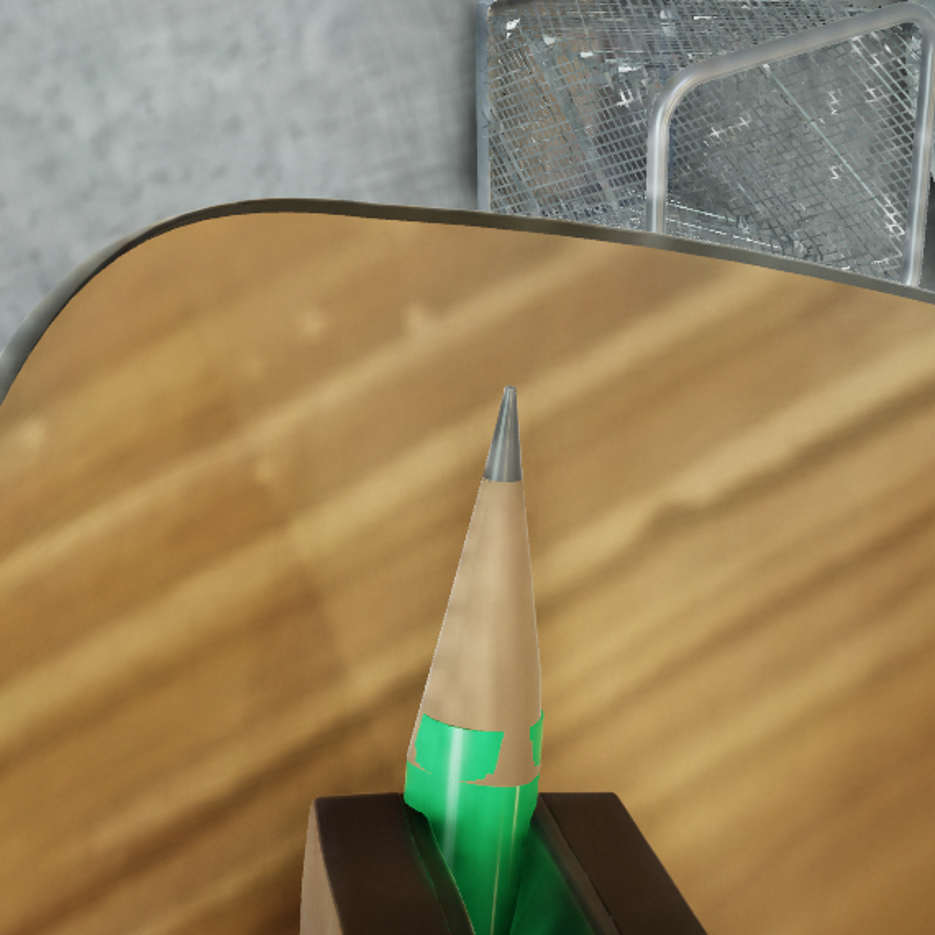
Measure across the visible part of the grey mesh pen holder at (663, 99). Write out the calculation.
Actual size ≈ 13.1 cm
Edges: (476, 67), (933, 146)
Apparent size = √((933 − 476)² + (146 − 67)²) = 464 px
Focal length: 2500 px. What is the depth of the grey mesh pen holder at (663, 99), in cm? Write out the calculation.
Depth = focal length × actual size ÷ apparent size = 2500 × 13.1 ÷ 464 = 70.6 cm
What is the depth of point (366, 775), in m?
0.18
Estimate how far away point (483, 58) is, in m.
0.74
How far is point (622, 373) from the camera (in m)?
0.18
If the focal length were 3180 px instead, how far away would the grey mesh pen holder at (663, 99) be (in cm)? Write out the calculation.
Depth = focal length × actual size ÷ apparent size = 3180 × 13.1 ÷ 464 = 89.8 cm
